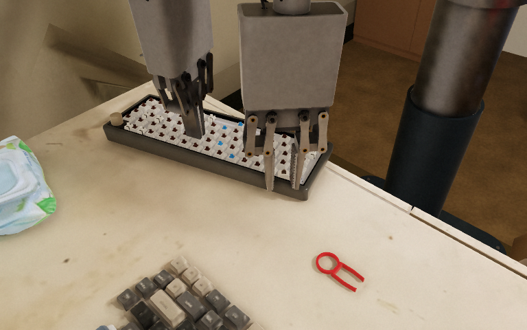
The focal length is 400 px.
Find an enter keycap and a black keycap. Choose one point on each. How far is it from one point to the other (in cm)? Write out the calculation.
Enter keycap: pixel (159, 300), depth ≈ 40.1 cm
Black keycap: pixel (145, 311), depth ≈ 39.4 cm
Gap in the image plane ≈ 1.4 cm
Depth gap = 40.1 - 39.4 = 0.7 cm
Distance = sqrt(gap in the image plane^2 + depth gap^2) = sqrt(1.4^2 + 0.7^2) = 1.6 cm
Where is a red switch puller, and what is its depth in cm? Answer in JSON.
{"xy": [333, 273], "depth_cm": 42.1}
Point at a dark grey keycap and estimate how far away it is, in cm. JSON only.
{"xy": [127, 298], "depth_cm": 40.4}
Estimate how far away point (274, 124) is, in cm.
41.9
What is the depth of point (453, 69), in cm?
72.7
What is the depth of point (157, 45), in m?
0.427
